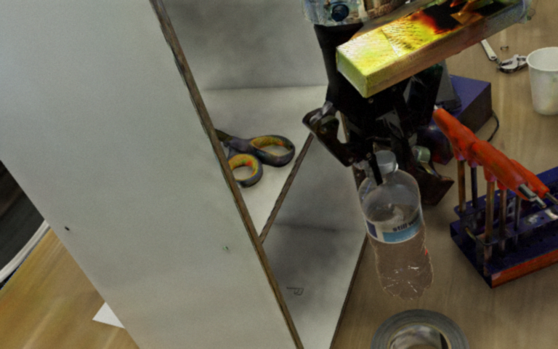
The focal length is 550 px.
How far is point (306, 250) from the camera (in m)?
0.946
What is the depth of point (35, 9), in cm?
44.4
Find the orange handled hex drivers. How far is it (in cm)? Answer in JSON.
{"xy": [479, 149], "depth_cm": 69.0}
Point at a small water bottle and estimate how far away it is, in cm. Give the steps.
Location: (399, 264)
Opposite edges: (369, 241), (425, 226)
Size in the image = sqrt((425 - 369)**2 + (241 - 226)**2) = 58 px
Actual size ~ 6.1 cm
Depth = focal length * actual size / size in the image = 550 * 6.1 / 58 = 57.8 cm
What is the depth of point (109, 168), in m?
0.559
